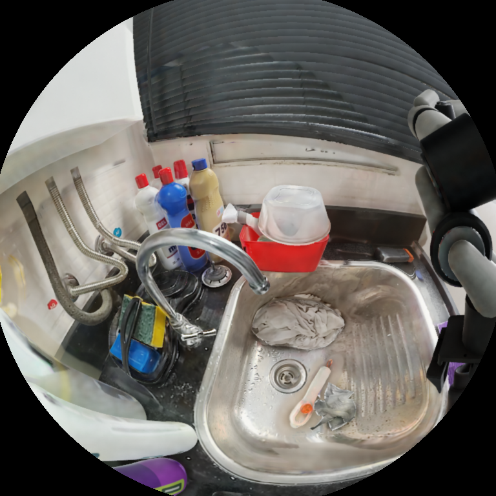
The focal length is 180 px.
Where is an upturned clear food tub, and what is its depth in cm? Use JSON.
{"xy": [281, 203], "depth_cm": 30.8}
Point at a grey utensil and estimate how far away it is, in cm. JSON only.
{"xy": [387, 254], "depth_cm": 34.9}
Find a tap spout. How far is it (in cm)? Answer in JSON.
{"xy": [225, 249], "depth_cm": 14.7}
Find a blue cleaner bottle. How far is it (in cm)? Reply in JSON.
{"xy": [179, 212], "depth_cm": 34.4}
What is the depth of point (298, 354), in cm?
41.4
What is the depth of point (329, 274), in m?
0.40
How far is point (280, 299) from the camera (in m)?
0.49
